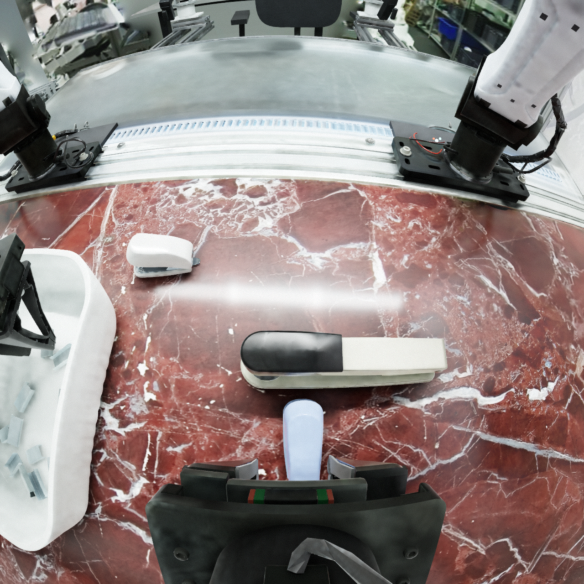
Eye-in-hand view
Where along the depth axis is the white small stapler seen at column 156, row 257, counting from the camera?
Around 23.3 centimetres.
farther from camera: the point at column 257, row 303 than the point at column 168, row 463? Write 1 for yes and 0 for no.
1
Is the blue small stapler seen at column 307, row 425 at a shallower depth than the point at column 272, row 190? Write 1 for yes and 0 for no.
1
At what distance from the camera does the point at column 224, row 100 appear?
Around 39.7 centimetres.
What's the range from the camera to the grey staples seen at column 12, row 439?
Around 17.0 centimetres.
distance the white small stapler seen at column 156, row 257 and the point at column 268, row 443
Around 17.5 centimetres.
